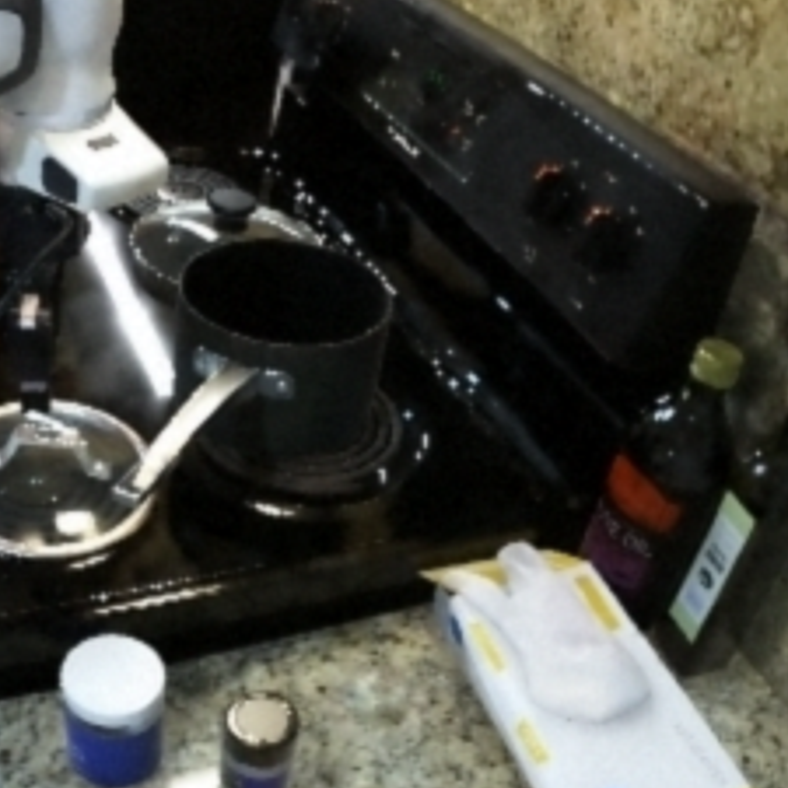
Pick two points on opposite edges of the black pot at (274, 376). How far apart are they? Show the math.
Real size ≈ 16.5 cm
Edges: (172, 359), (367, 420)
Size in the image = sqrt((367 - 172)^2 + (420 - 359)^2) = 204 px
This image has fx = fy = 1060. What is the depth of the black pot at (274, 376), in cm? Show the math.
Depth = focal length * real size / size in the image = 1060 * 16.5 / 204 = 85.7 cm
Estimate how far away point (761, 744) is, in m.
0.783
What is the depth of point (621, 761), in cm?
68.9
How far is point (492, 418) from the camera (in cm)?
96.3
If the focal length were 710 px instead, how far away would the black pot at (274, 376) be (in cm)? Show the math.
Depth = focal length * real size / size in the image = 710 * 16.5 / 204 = 57.4 cm
